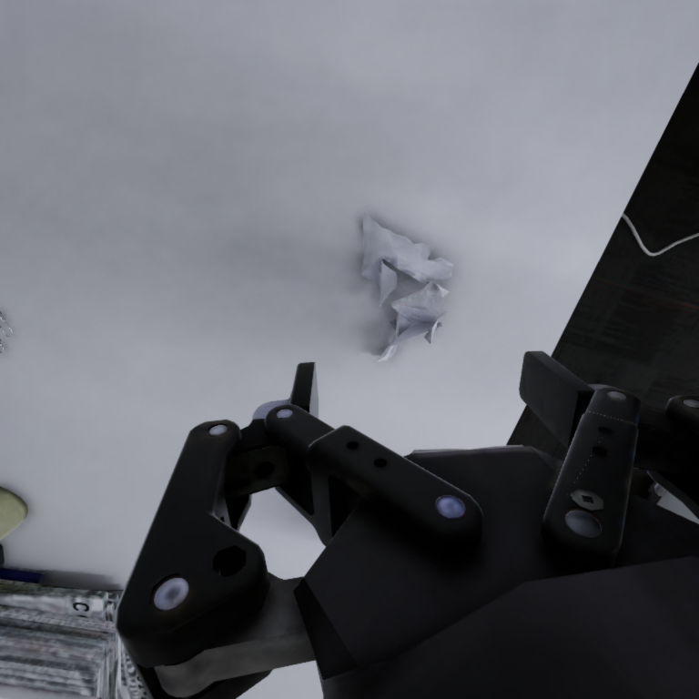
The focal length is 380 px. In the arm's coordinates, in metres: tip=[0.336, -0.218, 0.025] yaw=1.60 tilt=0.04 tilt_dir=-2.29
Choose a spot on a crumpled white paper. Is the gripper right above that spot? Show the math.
Crumpled white paper: pixel (419, 264)
Spot straight below the gripper: (385, 297)
Offset right in the picture ≈ 0.021 m
Offset up in the picture ≈ 0.026 m
Picture right, in the arm's axes = (cos(yaw), sin(yaw)) = (cos(1.60), sin(1.60)) = (-0.029, 1.000)
Picture up, in the arm's axes = (-sin(yaw), cos(yaw)) = (-1.000, -0.029)
Move = offset right × picture right + offset up × picture up = 0.021 × (-0.029, 1.000) + 0.026 × (-1.000, -0.029) = (-0.027, 0.020) m
Target = tip + move = (0.336, -0.218) + (-0.027, 0.020) = (0.309, -0.198) m
Length of the move = √((-0.027)² + 0.020²) = 0.034 m
Lined up (within 0.02 m)? 0.034 ≥ 0.02, so no
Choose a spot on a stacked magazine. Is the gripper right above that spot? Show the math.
Stacked magazine: pixel (86, 655)
Spot straight below the gripper: (385, 297)
Offset right in the picture ≈ -0.279 m
Offset up in the picture ≈ -0.304 m
Picture right, in the arm's axes = (cos(yaw), sin(yaw)) = (cos(1.60), sin(1.60)) = (-0.029, 1.000)
Picture up, in the arm's axes = (-sin(yaw), cos(yaw)) = (-1.000, -0.029)
Move = offset right × picture right + offset up × picture up = -0.279 × (-0.029, 1.000) + (-0.304) × (-1.000, -0.029) = (0.312, -0.270) m
Target = tip + move = (0.336, -0.218) + (0.312, -0.270) = (0.648, -0.488) m
Length of the move = √(0.312² + (-0.270)²) = 0.413 m
Lined up (within 0.02 m)? 0.413 ≥ 0.02, so no
